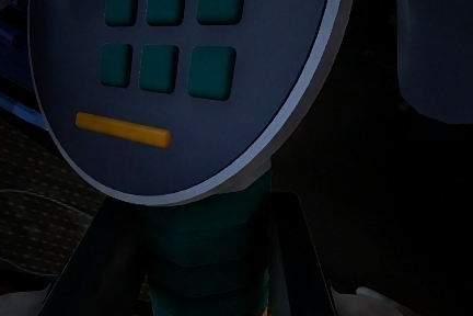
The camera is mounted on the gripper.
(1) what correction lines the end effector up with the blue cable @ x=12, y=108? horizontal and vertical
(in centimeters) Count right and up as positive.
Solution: (-8.2, 0.9)
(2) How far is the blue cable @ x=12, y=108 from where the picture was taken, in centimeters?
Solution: 12.5
